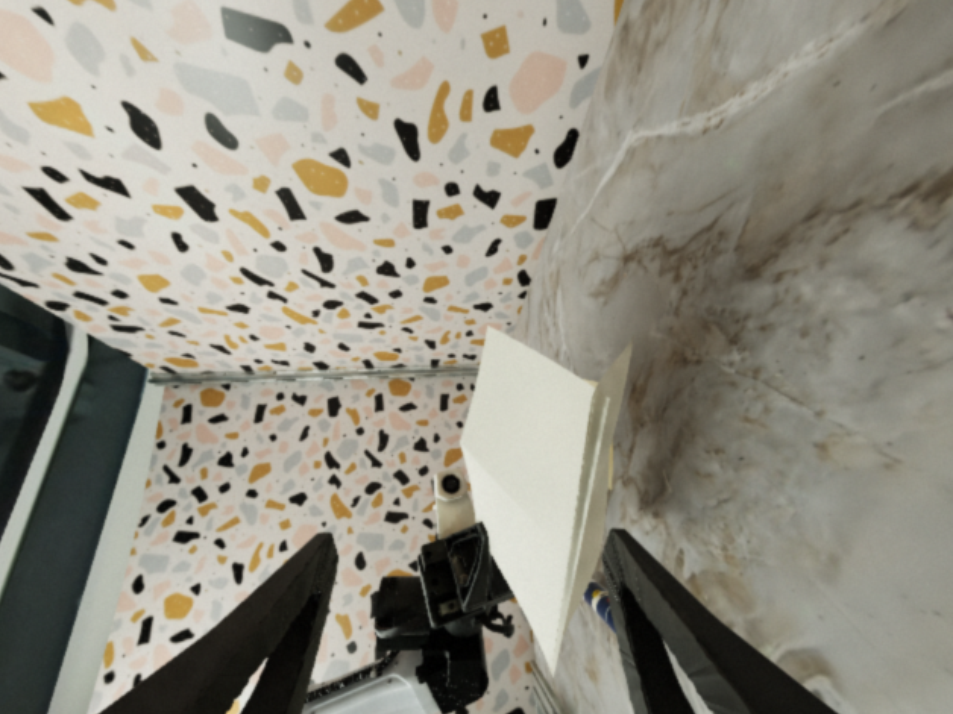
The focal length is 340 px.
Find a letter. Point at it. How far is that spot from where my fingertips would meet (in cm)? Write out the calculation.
Where the fingertips would meet: pixel (471, 546), depth ≈ 9.8 cm
Letter: pixel (534, 496), depth ≈ 19.0 cm
Ahead = object depth - fingertip depth = 19.0 - 9.8 = 9.2 cm
Right of the fingertips ≈ 3.2 cm
Down from the fingertips ≈ 1.5 cm
Distance = sqrt(ahead^2 + right^2 + down^2) = sqrt(9.2^2 + 3.2^2 + 1.5^2) = 9.9 cm
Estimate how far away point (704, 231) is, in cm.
21.4
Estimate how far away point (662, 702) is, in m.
0.076
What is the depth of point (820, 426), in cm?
15.3
